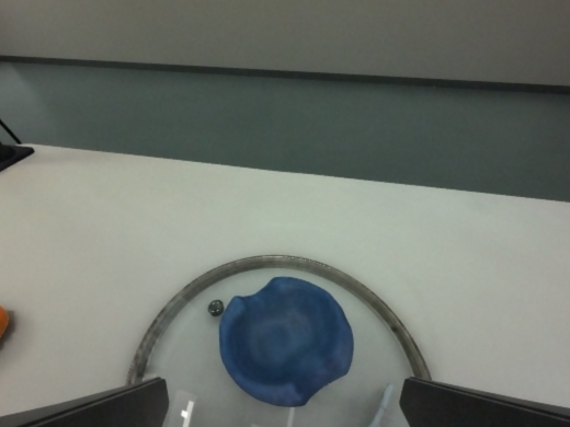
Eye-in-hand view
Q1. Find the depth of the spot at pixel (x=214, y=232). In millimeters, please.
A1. Roughly 244 millimeters.

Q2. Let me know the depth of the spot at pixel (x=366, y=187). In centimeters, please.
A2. Close to 31.7 centimeters.

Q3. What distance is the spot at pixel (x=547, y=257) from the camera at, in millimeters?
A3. That's 246 millimeters.

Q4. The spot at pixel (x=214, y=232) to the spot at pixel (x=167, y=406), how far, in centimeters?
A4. Approximately 17.5 centimeters.

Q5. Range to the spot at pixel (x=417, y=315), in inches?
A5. Depth: 7.5 inches.

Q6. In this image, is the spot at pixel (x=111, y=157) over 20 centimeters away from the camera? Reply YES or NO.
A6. YES

